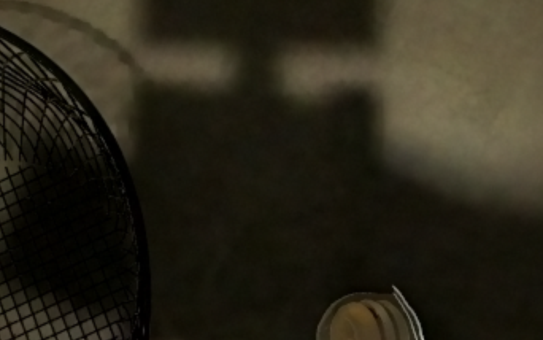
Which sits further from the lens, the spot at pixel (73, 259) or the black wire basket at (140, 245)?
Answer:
The spot at pixel (73, 259)
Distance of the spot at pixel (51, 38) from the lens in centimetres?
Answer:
30.0 cm
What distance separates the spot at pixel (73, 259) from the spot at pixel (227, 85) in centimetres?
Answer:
10.4 cm
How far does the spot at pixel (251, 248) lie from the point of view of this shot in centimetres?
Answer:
28.7 cm
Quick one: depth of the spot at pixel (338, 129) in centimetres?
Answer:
28.9 cm
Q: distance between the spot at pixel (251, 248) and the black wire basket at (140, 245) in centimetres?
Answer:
11.1 cm
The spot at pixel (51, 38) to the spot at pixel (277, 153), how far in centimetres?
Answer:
11.9 cm
